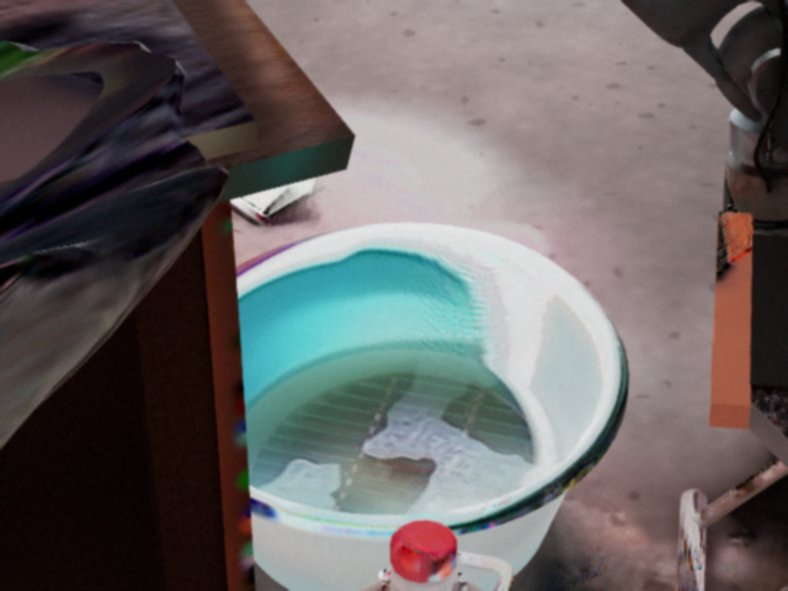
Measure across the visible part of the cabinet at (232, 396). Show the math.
Physical size ≈ 1.8 cm
Edges: (213, 398), (243, 395)
Size in the image = √((243 - 213)² + (398 - 395)²) = 30 px
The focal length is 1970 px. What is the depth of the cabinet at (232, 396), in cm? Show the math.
Depth = focal length · physical size / size in the image = 1970 · 1.8 / 30 = 118.2 cm
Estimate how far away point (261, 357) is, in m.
1.825
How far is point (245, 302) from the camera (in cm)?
180.2
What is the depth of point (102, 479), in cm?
117.3
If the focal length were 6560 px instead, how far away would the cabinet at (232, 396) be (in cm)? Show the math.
Depth = focal length · physical size / size in the image = 6560 · 1.8 / 30 = 393.6 cm
